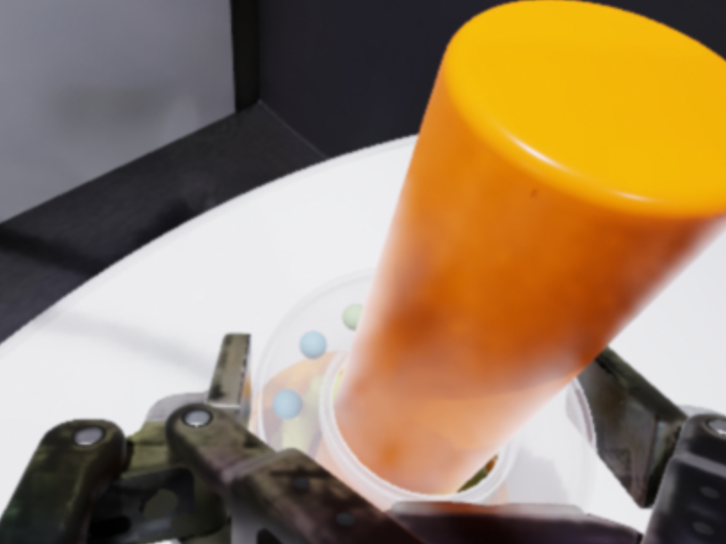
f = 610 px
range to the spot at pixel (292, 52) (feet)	5.7
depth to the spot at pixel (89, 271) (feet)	5.0
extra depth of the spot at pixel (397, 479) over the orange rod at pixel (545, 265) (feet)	0.2
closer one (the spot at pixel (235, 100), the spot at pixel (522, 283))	spot at pixel (522, 283)
